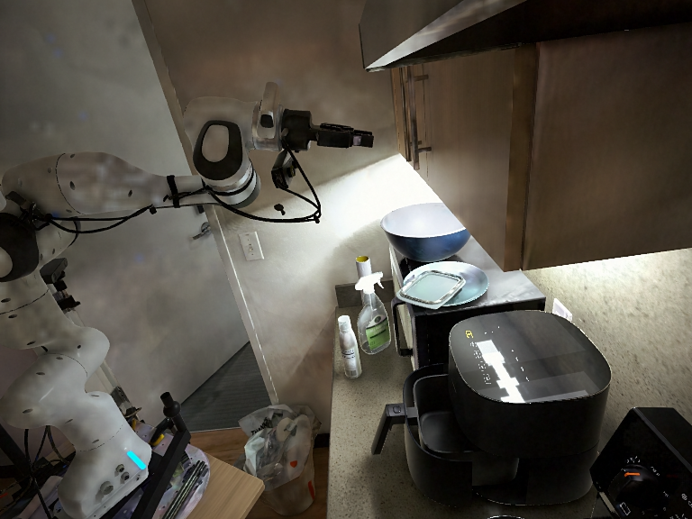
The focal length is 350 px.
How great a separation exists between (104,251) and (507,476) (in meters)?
1.95

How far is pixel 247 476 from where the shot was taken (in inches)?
36.13

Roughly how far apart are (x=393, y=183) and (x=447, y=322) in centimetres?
55.8

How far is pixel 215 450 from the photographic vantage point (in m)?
1.95

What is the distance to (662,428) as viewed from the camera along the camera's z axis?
0.47m

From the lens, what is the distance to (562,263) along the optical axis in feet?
1.35

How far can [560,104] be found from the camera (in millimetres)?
335

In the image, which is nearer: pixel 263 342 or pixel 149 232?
pixel 263 342

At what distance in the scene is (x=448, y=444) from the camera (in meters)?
0.83

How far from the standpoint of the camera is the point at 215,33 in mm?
1040

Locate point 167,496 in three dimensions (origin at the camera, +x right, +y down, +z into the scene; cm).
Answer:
(-45.0, 59.8, 88.9)

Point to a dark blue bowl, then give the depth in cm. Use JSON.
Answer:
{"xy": [420, 224], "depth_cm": 123.3}

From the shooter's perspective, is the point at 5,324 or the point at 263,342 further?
the point at 263,342

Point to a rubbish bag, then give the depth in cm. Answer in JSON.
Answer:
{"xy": [282, 452], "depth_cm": 141.8}

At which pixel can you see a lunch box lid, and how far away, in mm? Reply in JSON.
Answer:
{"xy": [418, 292], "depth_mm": 928}

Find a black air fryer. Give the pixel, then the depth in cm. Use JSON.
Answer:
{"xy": [511, 374], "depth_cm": 64.7}

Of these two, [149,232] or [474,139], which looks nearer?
[474,139]

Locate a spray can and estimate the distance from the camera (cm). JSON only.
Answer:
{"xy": [349, 342], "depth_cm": 103.5}

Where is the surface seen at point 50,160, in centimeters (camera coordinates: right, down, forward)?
(-49.8, -16.6, 59.4)

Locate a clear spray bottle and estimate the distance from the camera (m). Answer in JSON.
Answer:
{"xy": [376, 332], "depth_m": 1.153}

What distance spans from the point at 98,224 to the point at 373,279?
4.881ft

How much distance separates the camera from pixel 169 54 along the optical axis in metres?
1.06
